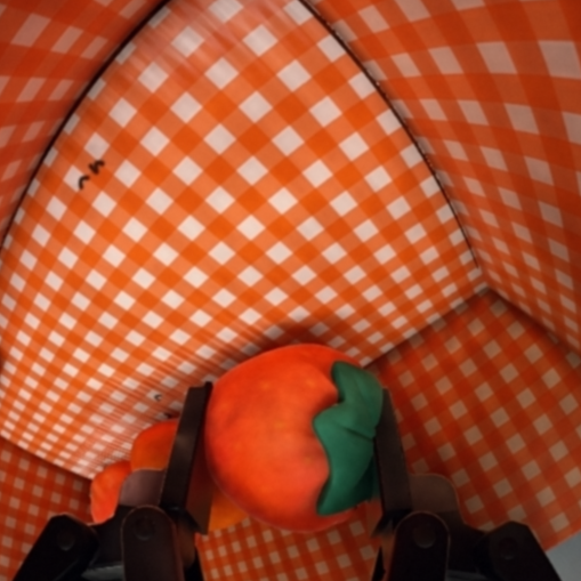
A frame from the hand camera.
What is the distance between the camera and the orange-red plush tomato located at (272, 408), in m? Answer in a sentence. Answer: The camera sees the orange-red plush tomato located at (272, 408) at a depth of 0.073 m.
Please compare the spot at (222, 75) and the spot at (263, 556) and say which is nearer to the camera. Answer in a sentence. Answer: When the spot at (222, 75) and the spot at (263, 556) are compared by distance to the camera, the closer is the spot at (222, 75).
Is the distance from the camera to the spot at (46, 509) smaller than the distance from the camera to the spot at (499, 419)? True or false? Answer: False.
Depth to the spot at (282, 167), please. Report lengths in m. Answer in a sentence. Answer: From the lens, the spot at (282, 167) is about 0.077 m away.
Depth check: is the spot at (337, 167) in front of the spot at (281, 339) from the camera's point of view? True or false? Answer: True.
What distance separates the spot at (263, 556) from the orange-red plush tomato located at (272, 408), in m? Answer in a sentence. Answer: The real-world distance between the spot at (263, 556) and the orange-red plush tomato located at (272, 408) is approximately 0.100 m.
